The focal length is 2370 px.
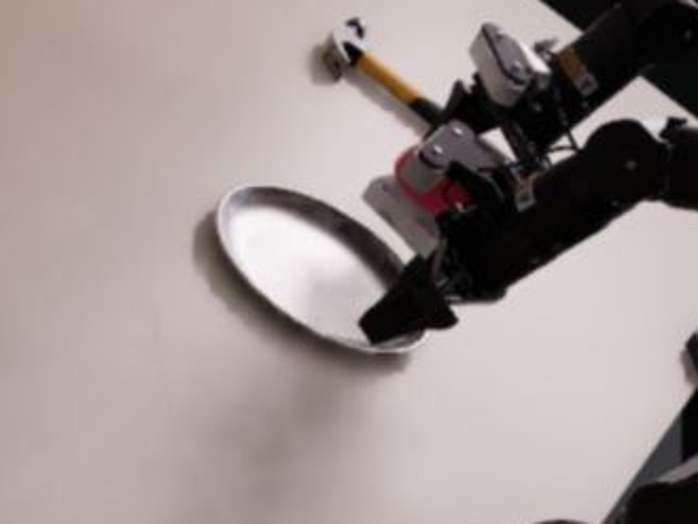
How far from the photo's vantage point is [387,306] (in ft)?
5.54

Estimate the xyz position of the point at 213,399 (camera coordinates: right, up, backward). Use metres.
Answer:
(-0.100, -0.101, -1.732)

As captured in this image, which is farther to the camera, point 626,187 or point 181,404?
point 181,404

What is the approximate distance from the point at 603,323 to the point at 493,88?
356 millimetres

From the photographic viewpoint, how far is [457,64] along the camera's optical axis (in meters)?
2.43

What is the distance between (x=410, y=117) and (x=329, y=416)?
546 mm

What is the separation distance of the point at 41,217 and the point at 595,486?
501 mm

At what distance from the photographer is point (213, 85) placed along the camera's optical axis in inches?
83.12

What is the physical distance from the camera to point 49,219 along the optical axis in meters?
1.80

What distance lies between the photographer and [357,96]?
7.378 ft

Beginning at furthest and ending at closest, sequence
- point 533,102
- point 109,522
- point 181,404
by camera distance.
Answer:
point 533,102 > point 181,404 > point 109,522

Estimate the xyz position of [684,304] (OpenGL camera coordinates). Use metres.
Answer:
(0.322, -0.041, -2.275)

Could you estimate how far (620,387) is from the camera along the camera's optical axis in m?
2.08

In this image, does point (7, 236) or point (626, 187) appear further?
point (7, 236)

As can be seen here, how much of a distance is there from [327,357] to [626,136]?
37.5cm

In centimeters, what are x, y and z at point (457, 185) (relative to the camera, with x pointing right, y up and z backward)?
(8.9, 6.3, -194.8)

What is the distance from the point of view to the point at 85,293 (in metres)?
1.75

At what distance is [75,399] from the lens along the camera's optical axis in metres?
1.64

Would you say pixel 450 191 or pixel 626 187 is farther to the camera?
pixel 450 191

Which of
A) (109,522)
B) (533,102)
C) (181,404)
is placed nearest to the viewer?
(109,522)

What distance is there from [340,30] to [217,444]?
0.69 metres

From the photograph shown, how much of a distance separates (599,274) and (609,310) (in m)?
0.06

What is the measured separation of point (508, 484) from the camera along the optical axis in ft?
6.09
